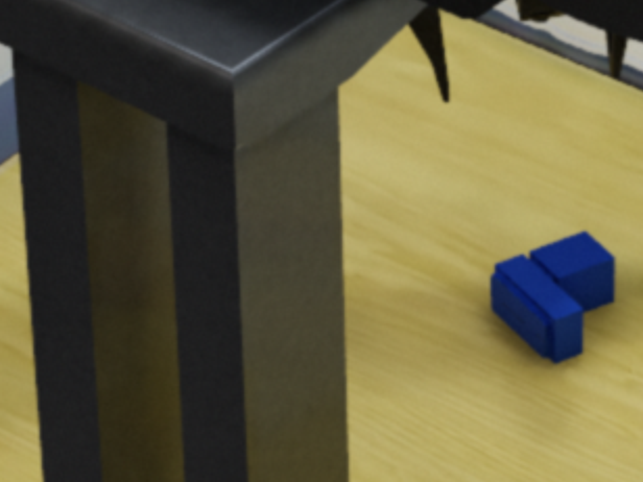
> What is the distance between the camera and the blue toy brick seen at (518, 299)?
2.9 metres.
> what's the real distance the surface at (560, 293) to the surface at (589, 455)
0.1 metres.
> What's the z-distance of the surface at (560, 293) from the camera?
2.9 metres.
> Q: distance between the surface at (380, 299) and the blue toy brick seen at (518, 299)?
0.1 metres.
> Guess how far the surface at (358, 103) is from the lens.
3.1 metres.
